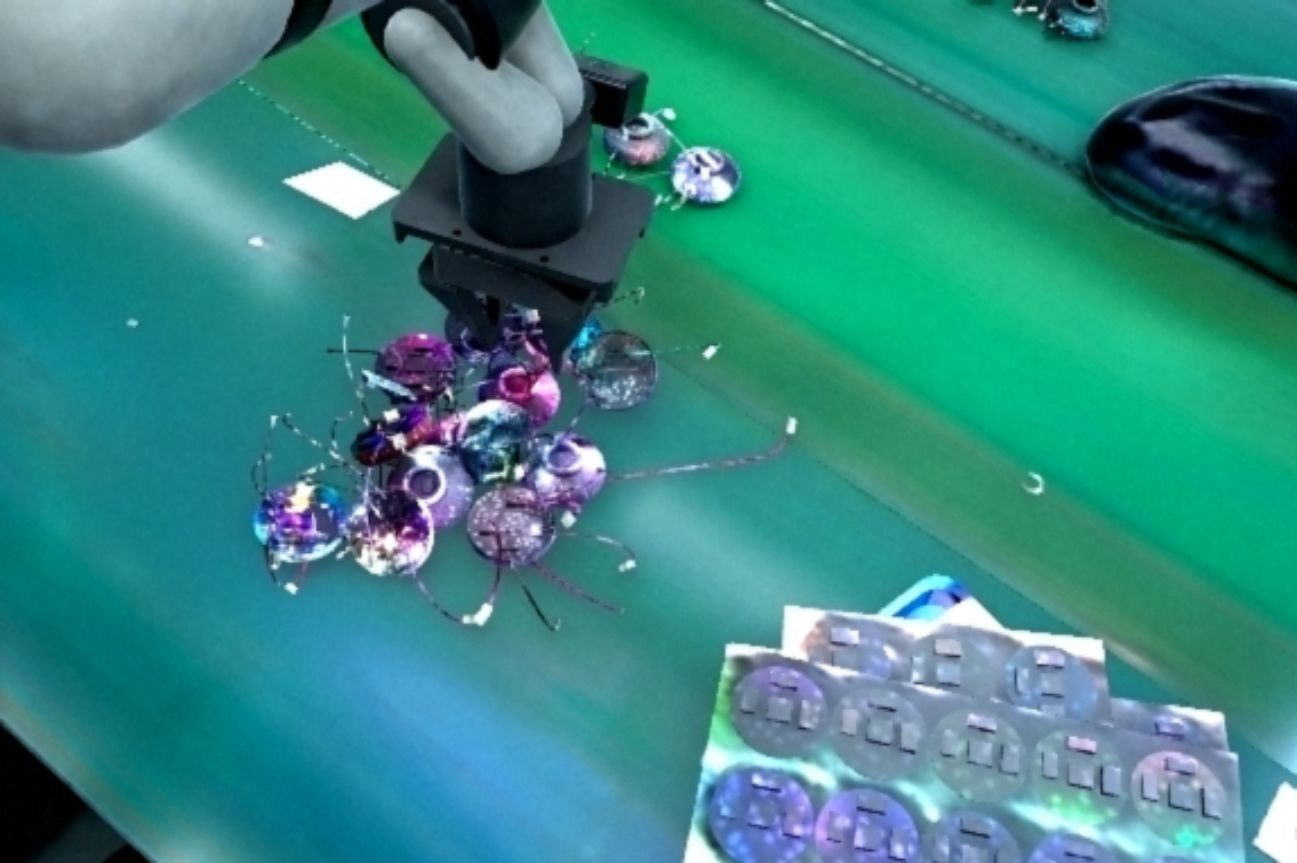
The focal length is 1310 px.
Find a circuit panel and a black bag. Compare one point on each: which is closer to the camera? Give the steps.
Circuit panel: at (1045, 660), depth ≈ 57.8 cm
Black bag: at (1178, 154), depth ≈ 82.1 cm
Depths: 57.8 < 82.1
Closer to the camera: circuit panel
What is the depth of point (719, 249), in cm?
77.6
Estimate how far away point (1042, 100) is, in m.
0.90
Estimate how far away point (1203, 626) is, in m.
0.66
